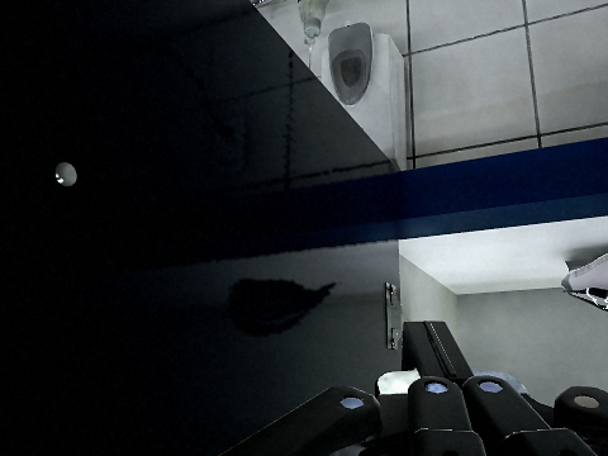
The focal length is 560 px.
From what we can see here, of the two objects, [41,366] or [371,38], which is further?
[371,38]

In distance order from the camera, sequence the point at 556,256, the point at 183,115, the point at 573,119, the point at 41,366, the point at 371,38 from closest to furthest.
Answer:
the point at 41,366 → the point at 183,115 → the point at 556,256 → the point at 573,119 → the point at 371,38

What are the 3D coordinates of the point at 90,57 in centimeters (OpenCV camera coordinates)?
(-8.1, -6.5, 22.0)

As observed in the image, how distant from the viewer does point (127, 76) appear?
0.237 m

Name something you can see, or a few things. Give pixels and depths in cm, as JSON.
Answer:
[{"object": "grey wall-mounted dispenser", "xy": [355, 44], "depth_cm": 92.3}]

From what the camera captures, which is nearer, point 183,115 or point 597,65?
point 183,115

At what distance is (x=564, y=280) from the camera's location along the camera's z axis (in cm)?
56.7

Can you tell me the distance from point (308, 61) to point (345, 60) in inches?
7.92

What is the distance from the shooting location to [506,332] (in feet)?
2.612

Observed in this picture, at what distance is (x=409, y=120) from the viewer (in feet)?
3.182

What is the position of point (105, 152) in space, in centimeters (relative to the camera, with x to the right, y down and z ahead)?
(-7.6, -2.9, 22.1)

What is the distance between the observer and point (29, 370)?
182 millimetres

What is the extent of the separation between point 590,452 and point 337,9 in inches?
44.20

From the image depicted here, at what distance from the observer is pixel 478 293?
2.720ft

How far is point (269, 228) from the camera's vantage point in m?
0.325

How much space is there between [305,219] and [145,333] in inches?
6.39

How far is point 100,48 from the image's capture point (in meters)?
0.225

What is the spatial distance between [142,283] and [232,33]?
15.7 centimetres
